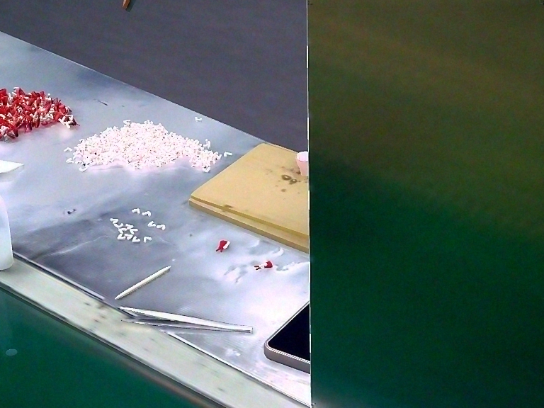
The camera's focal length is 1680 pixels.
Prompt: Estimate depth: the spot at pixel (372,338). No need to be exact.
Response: ~4 ft

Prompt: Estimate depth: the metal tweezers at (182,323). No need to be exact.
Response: ~5 ft

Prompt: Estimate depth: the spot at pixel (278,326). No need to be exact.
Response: ~5 ft

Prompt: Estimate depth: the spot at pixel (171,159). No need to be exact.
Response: ~5 ft

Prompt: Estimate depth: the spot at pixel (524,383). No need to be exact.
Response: ~4 ft

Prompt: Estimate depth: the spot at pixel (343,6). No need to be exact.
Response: ~4 ft

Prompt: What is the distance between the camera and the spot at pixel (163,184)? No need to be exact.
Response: ~5 ft

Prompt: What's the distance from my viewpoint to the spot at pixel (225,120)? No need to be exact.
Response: ~11 ft

